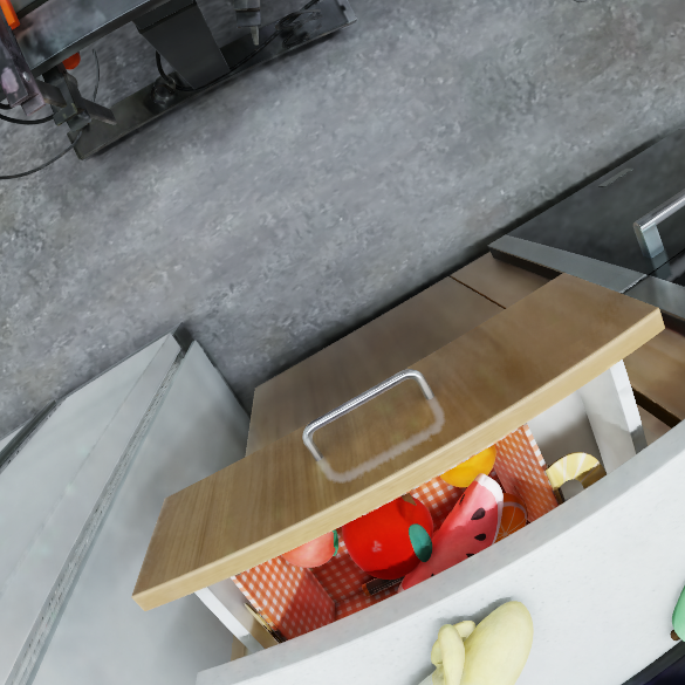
the banana plush toy at x=468, y=657 or pixel x=595, y=666 farther away = pixel x=595, y=666
further back: pixel x=549, y=117 or pixel x=588, y=340 = pixel x=549, y=117
depth at the drawer at x=473, y=402 (centimetres) = 39.0
